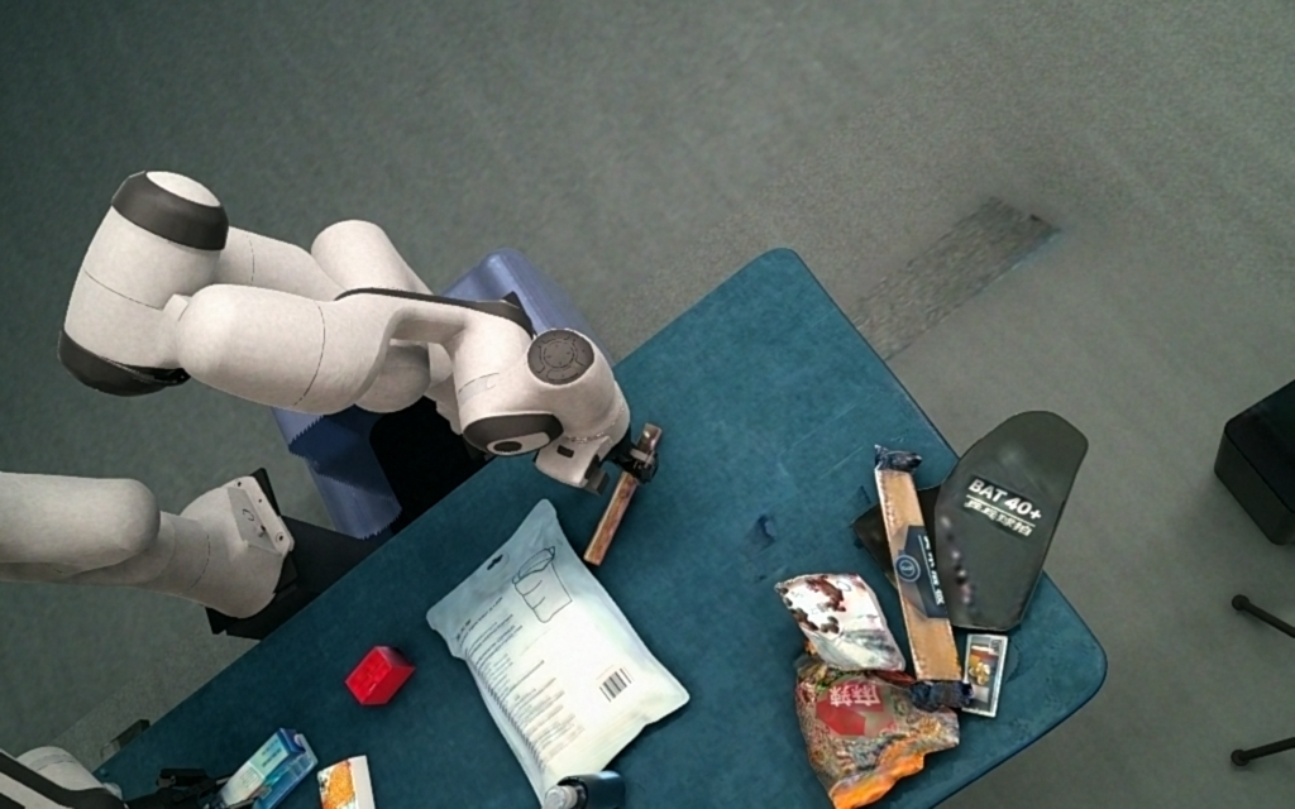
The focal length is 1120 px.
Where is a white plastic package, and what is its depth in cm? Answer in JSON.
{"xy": [563, 633], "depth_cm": 145.8}
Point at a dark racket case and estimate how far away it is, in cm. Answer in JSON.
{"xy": [1024, 459], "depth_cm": 132.3}
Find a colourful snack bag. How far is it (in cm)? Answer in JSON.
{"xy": [875, 723], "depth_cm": 127.6}
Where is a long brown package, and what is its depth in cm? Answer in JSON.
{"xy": [916, 603], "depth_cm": 129.2}
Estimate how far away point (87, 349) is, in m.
1.028
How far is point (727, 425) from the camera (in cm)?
150.4
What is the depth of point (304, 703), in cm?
163.2
